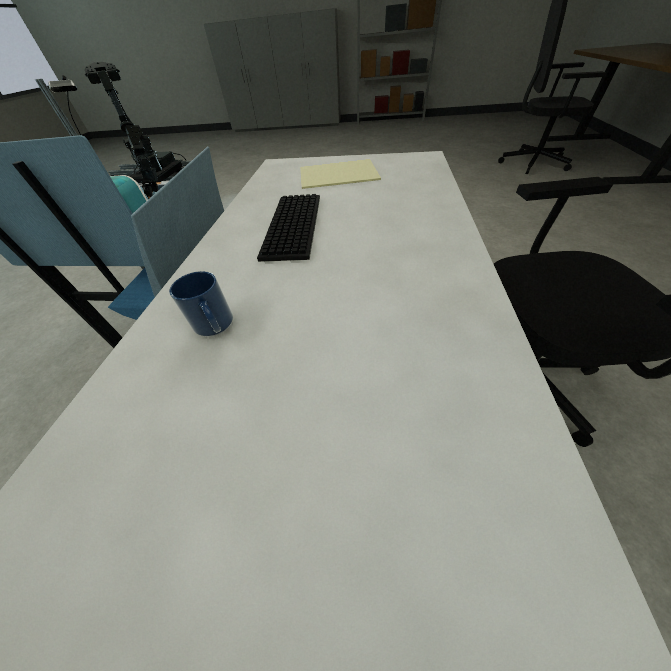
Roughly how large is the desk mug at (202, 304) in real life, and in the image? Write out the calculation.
Real size: about 12.5 cm
Edge pixels: (187, 274), (217, 334)
Apparent size = sqrt((217 - 187)^2 + (334 - 274)^2) = 67 px
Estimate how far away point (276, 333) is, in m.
0.521
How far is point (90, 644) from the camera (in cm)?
26.7
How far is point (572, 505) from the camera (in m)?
0.311
